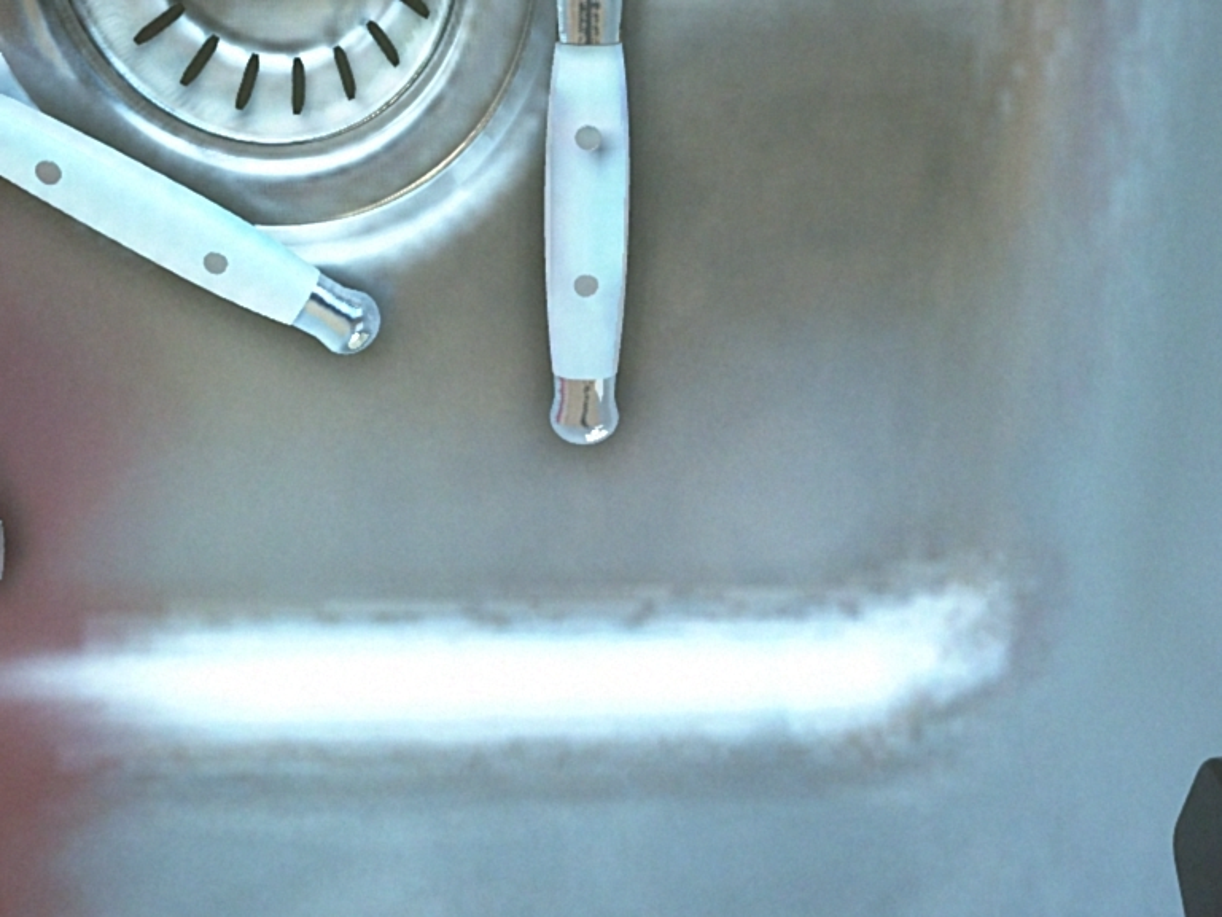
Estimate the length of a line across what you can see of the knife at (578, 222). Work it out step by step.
Physical size ~ 1.7 cm
Endpoints: (546, 222), (628, 222)
Size in pixels = 628 - 546 = 82 px
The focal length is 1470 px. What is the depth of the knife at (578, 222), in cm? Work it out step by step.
Depth = focal length * physical size / size in pixels = 1470 * 1.7 / 82 = 30.5 cm
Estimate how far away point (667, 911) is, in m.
0.301
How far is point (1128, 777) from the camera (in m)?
0.281
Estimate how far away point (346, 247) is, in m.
0.313
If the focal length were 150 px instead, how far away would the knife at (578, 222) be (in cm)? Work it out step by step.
Depth = focal length * physical size / size in pixels = 150 * 1.7 / 82 = 3.1 cm
